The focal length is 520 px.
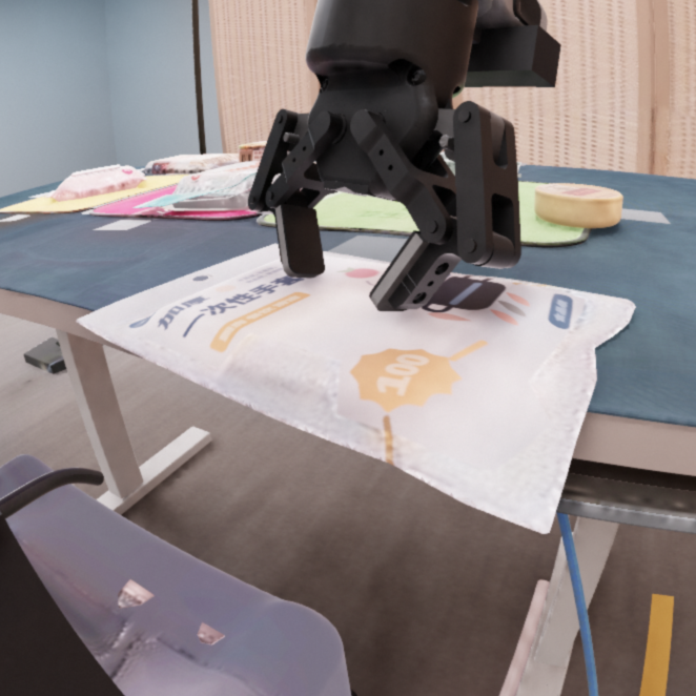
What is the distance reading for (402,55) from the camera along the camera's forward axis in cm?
18.0

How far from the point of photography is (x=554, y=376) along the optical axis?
0.19 meters

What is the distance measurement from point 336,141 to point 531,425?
14.9 centimetres

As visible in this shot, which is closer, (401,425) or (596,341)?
(401,425)

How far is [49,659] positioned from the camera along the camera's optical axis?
0.506 feet

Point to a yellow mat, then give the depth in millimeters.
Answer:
(75, 207), 643 millimeters

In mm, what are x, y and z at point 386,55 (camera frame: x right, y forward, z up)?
(14, 181, 114)

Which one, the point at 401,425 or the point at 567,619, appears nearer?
the point at 401,425

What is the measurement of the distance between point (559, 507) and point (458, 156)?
0.451 feet

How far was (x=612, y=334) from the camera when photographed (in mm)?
216

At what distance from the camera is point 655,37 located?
83.5 centimetres

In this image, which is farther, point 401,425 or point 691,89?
point 691,89

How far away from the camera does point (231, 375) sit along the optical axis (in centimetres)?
20.1

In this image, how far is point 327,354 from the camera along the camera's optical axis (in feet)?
0.63

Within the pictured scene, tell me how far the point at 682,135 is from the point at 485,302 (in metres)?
1.06

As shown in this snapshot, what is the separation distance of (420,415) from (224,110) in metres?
1.82

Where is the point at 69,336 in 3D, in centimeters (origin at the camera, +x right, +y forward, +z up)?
(-56.4, 95.9, 1.1)

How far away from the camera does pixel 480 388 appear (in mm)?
174

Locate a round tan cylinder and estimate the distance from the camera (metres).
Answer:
(599, 215), 0.369 metres
